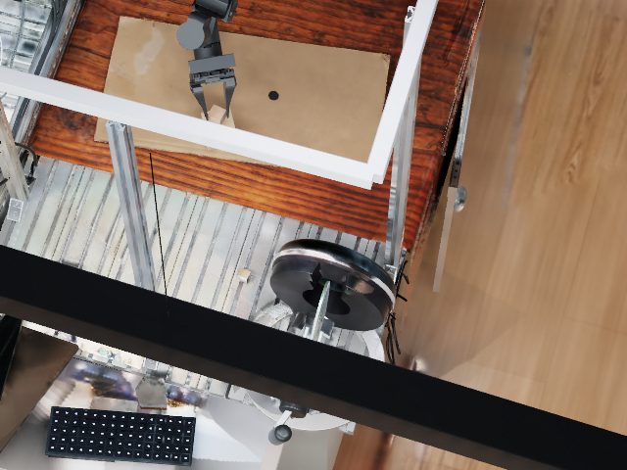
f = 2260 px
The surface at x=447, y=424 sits 2.84 metres from the camera.
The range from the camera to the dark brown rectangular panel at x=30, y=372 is 4.44 metres.
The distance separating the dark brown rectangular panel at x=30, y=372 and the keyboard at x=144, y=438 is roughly 0.26 metres.
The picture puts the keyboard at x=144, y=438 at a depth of 4.40 metres.
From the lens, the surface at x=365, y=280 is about 4.29 metres away.
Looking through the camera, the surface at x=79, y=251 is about 4.57 metres away.
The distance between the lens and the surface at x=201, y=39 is 4.43 metres.
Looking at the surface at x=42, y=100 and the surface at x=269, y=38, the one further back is the surface at x=269, y=38.
